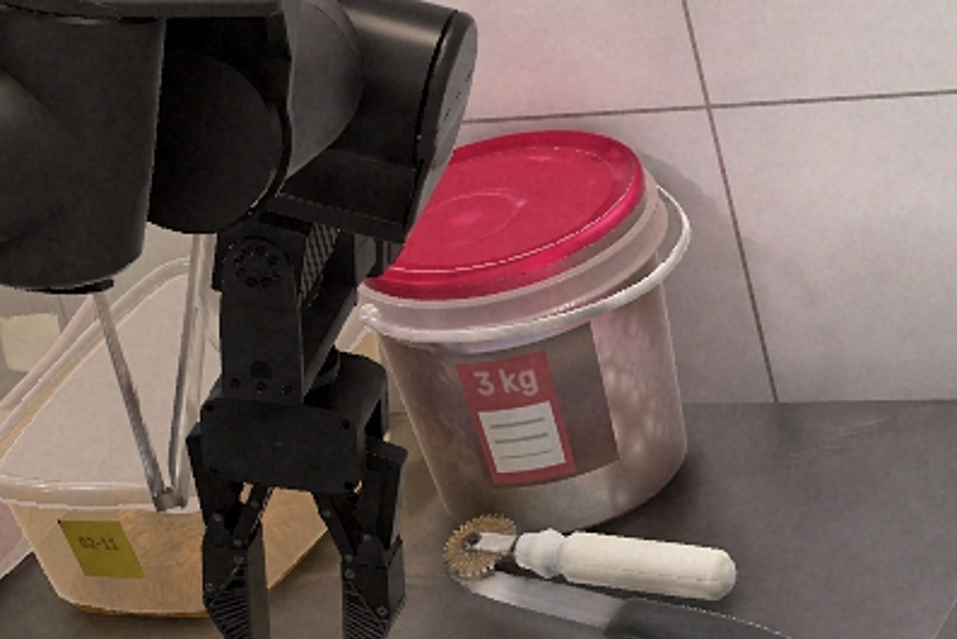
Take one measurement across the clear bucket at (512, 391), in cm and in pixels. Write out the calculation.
Physical size ≈ 15.2 cm
Edge pixels: (412, 428), (670, 328)
Size in the image = √((670 − 412)² + (428 − 328)²) = 277 px
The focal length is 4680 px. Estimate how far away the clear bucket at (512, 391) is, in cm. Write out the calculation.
Distance from the camera = focal length × physical size / size in the image = 4680 × 15.2 / 277 = 256.8 cm
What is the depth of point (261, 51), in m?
1.952
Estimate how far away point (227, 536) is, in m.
2.304
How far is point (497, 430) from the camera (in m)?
2.544
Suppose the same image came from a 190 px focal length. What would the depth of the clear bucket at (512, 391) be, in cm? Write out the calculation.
Distance from the camera = focal length × physical size / size in the image = 190 × 15.2 / 277 = 10.4 cm
